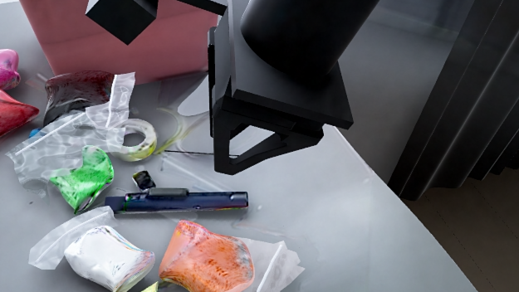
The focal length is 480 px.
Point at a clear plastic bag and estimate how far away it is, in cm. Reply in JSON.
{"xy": [58, 143], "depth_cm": 38.8}
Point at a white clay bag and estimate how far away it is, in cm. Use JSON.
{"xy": [97, 250], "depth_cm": 31.8}
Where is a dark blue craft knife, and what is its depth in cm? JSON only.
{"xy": [222, 201], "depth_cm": 36.9}
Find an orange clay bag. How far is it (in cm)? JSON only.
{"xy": [232, 291], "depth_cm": 32.2}
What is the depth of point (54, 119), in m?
0.40
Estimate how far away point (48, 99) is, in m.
0.42
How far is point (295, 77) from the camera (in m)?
0.25
